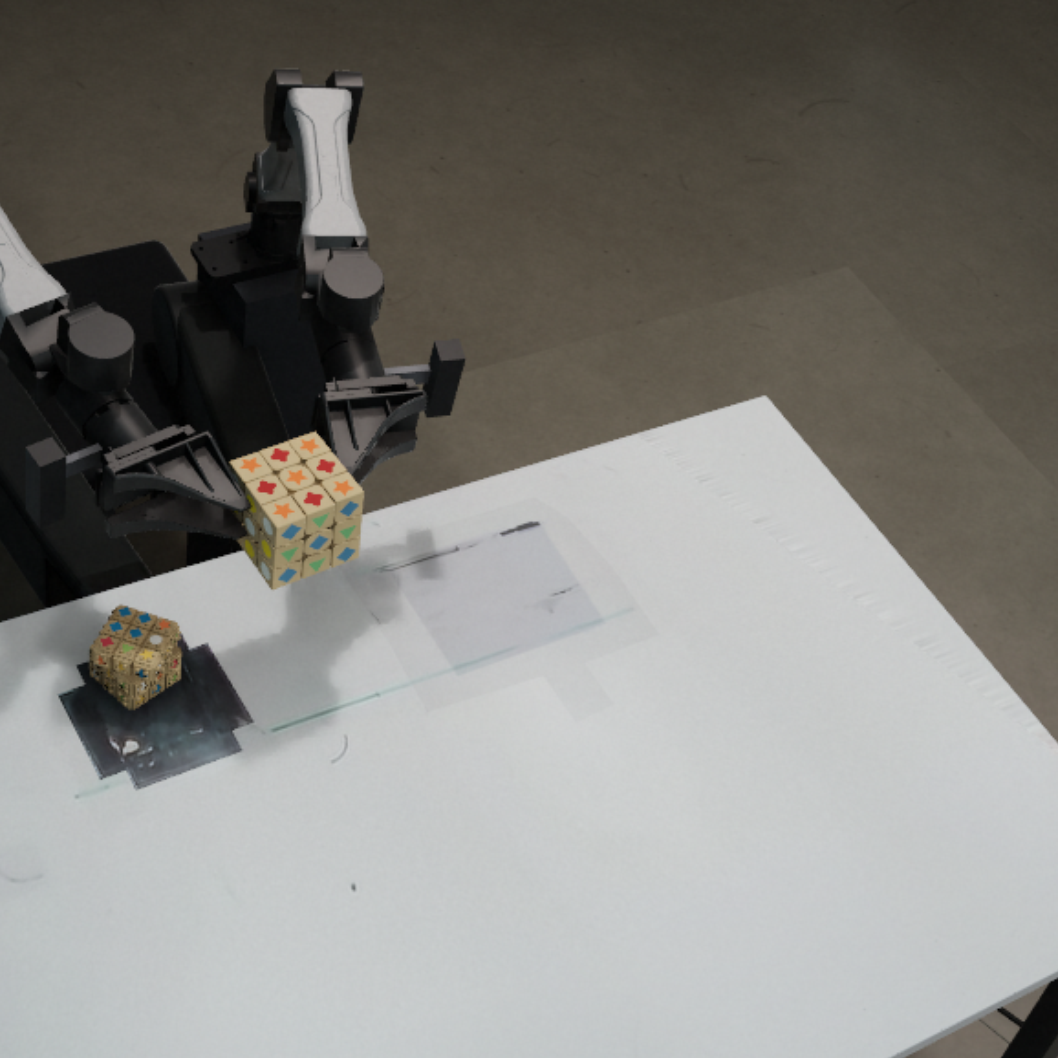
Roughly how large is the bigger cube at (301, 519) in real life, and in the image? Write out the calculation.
True size ≈ 12.2 cm
Edges: (275, 444), (320, 570)
Size in the image = √((320 − 275)² + (570 − 444)²) = 134 px
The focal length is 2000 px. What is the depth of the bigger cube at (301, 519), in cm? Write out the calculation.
Depth = focal length × true size ÷ size in the image = 2000 × 12.2 ÷ 134 = 182.1 cm
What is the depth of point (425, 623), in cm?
200.2
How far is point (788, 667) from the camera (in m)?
2.058
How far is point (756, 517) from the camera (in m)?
2.199
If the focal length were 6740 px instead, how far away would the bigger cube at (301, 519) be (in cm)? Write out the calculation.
Depth = focal length × true size ÷ size in the image = 6740 × 12.2 ÷ 134 = 613.6 cm
